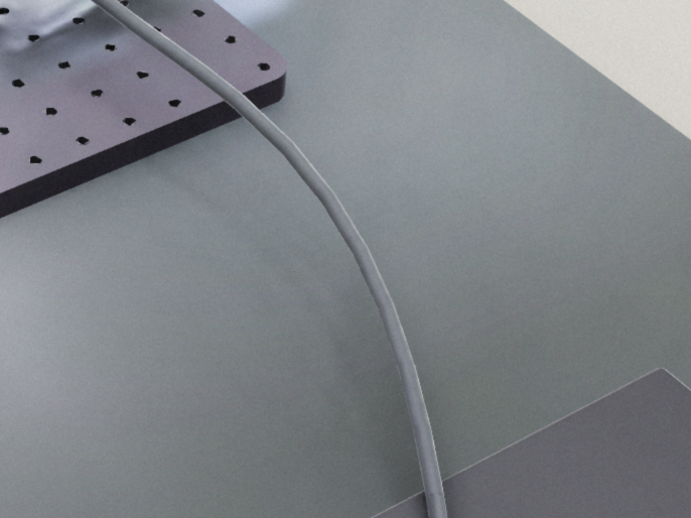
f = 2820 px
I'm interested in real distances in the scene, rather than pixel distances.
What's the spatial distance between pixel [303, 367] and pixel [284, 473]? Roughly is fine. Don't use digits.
Six centimetres.
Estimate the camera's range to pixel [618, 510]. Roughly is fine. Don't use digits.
One hundred nine centimetres.
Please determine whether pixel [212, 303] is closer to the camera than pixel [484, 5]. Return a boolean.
True
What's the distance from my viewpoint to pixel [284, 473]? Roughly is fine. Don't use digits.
One hundred thirteen centimetres.
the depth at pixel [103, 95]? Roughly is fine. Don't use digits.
One hundred twenty-eight centimetres.
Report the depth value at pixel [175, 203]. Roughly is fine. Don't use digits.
One hundred twenty-five centimetres.
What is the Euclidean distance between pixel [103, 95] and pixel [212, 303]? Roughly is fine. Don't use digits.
Fourteen centimetres.
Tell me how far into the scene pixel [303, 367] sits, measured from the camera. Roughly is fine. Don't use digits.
One hundred seventeen centimetres.
